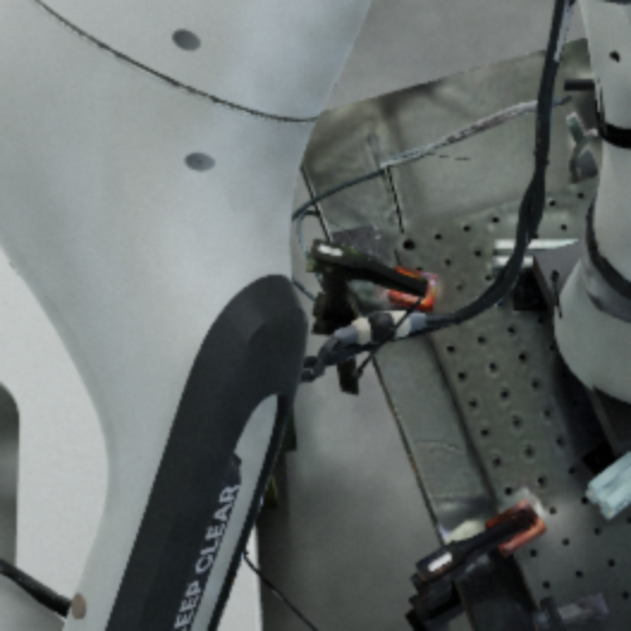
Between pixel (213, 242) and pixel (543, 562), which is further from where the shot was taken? pixel (543, 562)
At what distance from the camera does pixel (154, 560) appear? 44.9 cm
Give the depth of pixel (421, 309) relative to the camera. 111.7 cm
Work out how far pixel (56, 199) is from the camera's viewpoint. 42.6 cm
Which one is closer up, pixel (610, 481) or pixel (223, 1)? pixel (223, 1)
